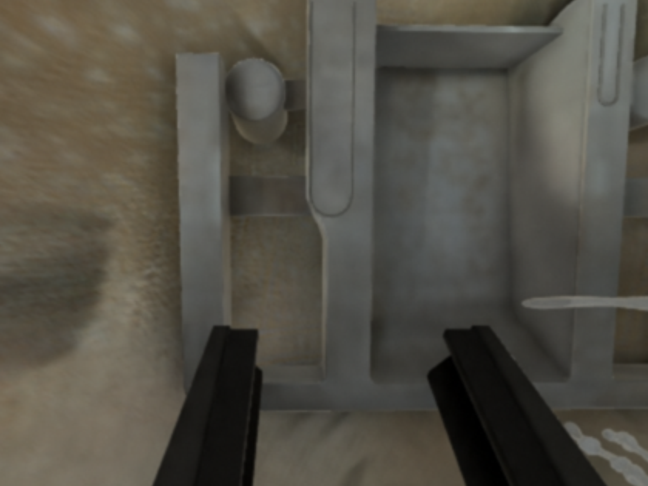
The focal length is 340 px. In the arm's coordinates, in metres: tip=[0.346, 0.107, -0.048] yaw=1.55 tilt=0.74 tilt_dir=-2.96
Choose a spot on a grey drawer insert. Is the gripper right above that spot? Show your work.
Grey drawer insert: at (409, 175)
Going straight down, the gripper lands at: (348, 333)
Gap right in the image ≈ 0.030 m
Gap up in the image ≈ 0.072 m
Image right, in the arm's axes = (cos(yaw), sin(yaw)) = (cos(1.55), sin(1.55)) = (0.021, 1.000)
Image up, in the arm's axes = (-sin(yaw), cos(yaw)) = (-1.000, 0.021)
Move = gap right × image right + gap up × image up = 0.030 × (0.021, 1.000) + 0.072 × (-1.000, 0.021) = (-0.071, 0.032) m
Target = tip + move = (0.346, 0.107) + (-0.071, 0.032) = (0.275, 0.139) m
Distance to move = √((-0.071)² + 0.032²) = 0.078 m
Lined up (within 0.02 m)? 0.078 ≥ 0.02, so no
